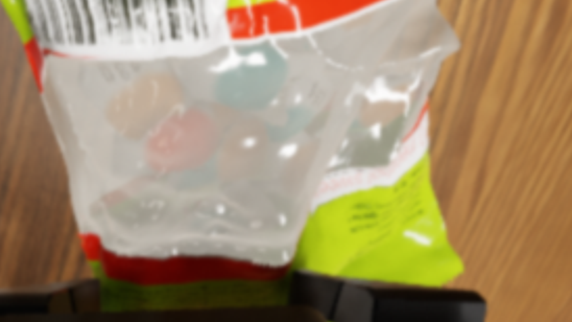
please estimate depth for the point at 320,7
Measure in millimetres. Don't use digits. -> one hundred twenty-two millimetres
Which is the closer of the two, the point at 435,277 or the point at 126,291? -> the point at 126,291
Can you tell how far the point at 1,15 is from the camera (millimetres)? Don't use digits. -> one hundred sixty-eight millimetres
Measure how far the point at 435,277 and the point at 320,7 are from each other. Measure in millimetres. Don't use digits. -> one hundred forty-nine millimetres
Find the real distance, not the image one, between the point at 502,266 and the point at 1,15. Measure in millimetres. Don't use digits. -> two hundred forty-three millimetres
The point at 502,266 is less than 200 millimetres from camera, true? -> no
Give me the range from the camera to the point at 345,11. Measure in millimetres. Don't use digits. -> one hundred twenty-seven millimetres
